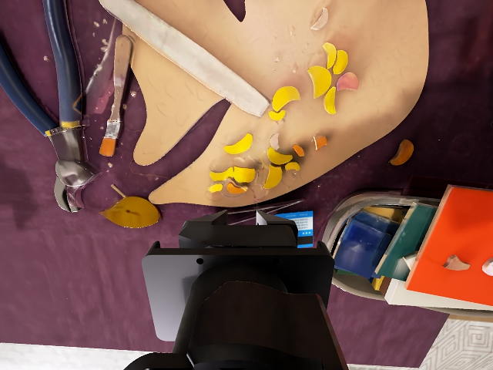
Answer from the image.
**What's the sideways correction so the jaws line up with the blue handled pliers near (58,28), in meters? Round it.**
left 0.17 meters

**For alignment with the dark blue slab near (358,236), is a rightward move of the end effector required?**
yes

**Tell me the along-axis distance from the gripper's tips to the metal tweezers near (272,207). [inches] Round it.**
2 inches

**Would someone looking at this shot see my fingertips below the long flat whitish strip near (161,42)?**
yes

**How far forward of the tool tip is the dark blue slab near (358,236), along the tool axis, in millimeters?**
15 millimeters

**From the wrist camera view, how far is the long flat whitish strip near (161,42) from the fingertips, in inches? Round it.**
7 inches

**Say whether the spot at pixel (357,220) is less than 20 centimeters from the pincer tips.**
yes

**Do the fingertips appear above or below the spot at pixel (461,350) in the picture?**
above

